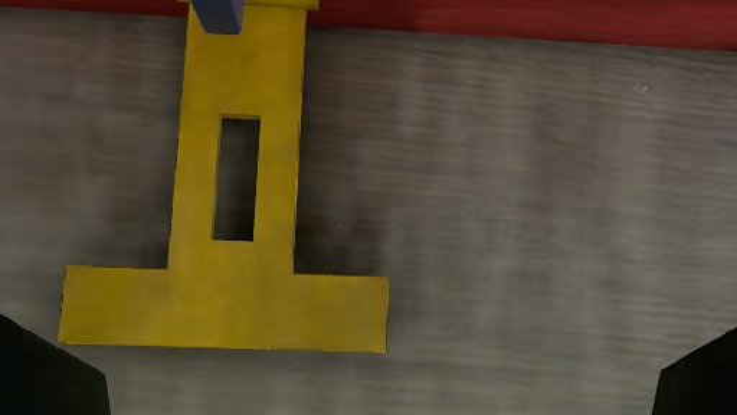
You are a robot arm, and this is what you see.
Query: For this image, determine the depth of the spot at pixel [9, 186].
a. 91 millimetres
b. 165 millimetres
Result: b.
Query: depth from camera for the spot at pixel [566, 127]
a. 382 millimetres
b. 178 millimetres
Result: b.
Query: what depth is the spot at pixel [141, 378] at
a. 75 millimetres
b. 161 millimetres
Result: b.
